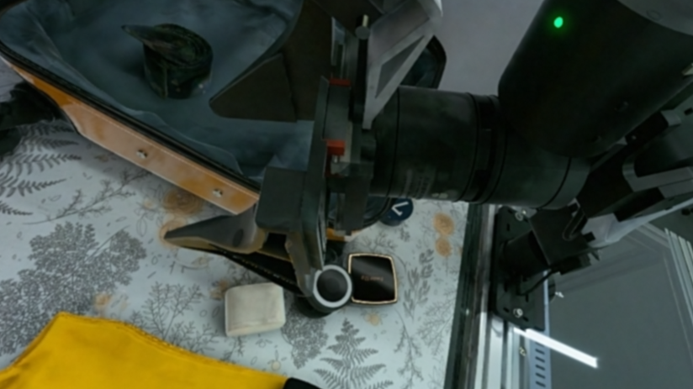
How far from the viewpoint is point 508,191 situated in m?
0.160

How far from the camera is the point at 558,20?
0.102 m

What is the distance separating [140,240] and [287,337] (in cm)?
18.4

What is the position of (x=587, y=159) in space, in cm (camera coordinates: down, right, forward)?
(-1.7, 11.5, 15.0)

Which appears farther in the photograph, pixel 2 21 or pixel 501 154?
pixel 2 21

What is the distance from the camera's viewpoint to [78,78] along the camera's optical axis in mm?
359

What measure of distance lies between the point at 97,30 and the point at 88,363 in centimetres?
36.7

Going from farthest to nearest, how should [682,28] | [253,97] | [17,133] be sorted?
[17,133]
[253,97]
[682,28]

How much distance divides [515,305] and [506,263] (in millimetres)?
62

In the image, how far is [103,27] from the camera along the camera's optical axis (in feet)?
1.512

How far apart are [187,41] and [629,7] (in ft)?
1.556

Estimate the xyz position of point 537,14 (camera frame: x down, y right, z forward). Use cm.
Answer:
(-6.4, 6.9, 11.6)

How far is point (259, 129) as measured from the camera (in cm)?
49.0

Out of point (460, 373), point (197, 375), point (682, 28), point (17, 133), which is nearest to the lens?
point (682, 28)

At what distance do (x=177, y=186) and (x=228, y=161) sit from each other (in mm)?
112

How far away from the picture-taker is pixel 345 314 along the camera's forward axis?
0.417 meters

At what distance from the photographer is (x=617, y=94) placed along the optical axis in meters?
0.100

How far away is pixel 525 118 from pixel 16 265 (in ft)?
1.427

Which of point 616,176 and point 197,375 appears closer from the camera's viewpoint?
point 616,176

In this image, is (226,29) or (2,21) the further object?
(226,29)

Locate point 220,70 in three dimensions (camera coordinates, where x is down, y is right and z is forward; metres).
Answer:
(-0.170, -0.164, 0.511)

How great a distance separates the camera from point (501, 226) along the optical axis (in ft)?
1.789

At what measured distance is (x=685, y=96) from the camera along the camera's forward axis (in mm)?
124
